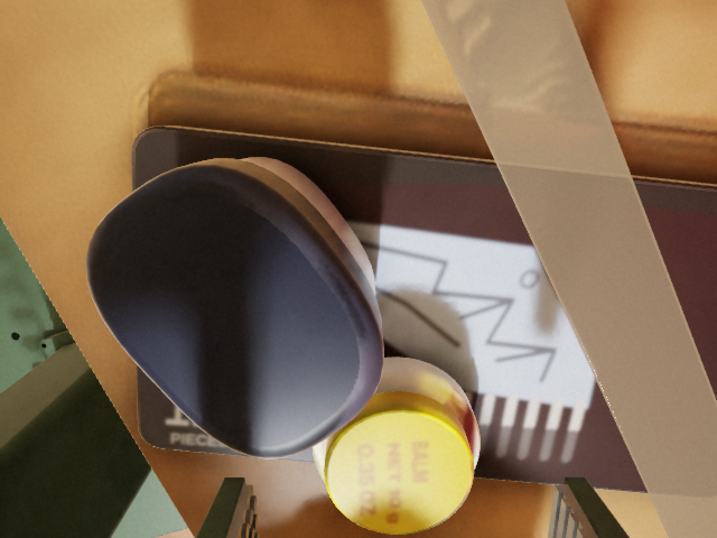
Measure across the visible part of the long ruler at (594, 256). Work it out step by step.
Actual span ≈ 3.0 cm
Opposite edges: (549, 278), (651, 230)
Span in pixels = √((651 - 549)² + (278 - 230)²) = 113 px
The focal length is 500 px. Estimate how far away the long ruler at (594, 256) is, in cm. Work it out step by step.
Depth = focal length · actual span / span in pixels = 500 · 3.0 / 113 = 13.3 cm
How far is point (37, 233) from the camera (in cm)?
15.3
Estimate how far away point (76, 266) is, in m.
0.156
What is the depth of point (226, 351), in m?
0.094
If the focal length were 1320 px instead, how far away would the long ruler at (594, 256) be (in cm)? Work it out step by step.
Depth = focal length · actual span / span in pixels = 1320 · 3.0 / 113 = 35.0 cm
